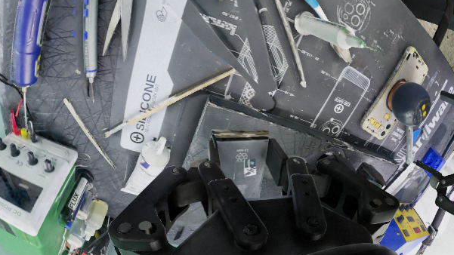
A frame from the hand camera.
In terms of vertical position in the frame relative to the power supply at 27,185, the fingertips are further up.
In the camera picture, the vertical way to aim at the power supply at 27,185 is down.
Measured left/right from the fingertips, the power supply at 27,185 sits 10.4 inches to the left.
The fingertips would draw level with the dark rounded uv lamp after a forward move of 1.7 inches.
